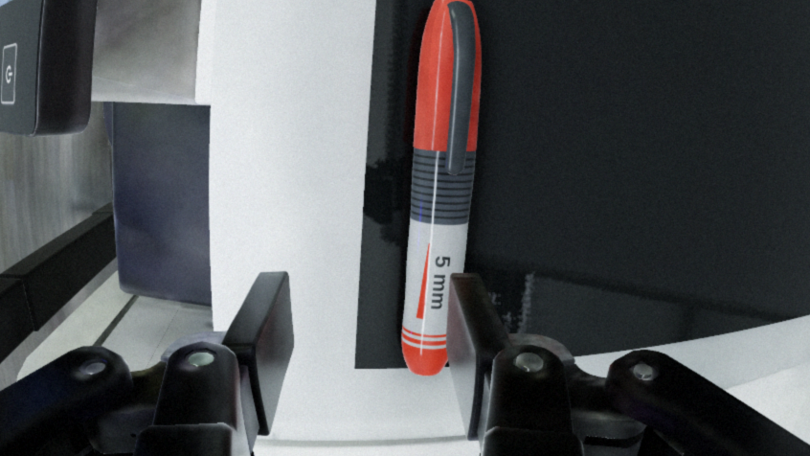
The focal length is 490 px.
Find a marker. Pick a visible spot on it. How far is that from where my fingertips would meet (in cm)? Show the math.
Where the fingertips would meet: pixel (370, 307), depth ≈ 12.1 cm
Marker: pixel (426, 270), depth ≈ 17.0 cm
Forward = object depth - fingertip depth = 17.0 - 12.1 = 4.9 cm
Right of the fingertips ≈ 1.9 cm
Down from the fingertips ≈ 0.0 cm
Total distance = sqrt(forward^2 + right^2 + down^2) = sqrt(4.9^2 + 1.9^2 + 0.0^2) = 5.3 cm
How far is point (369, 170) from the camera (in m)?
0.176
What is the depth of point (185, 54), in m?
0.183
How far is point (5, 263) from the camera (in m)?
1.092
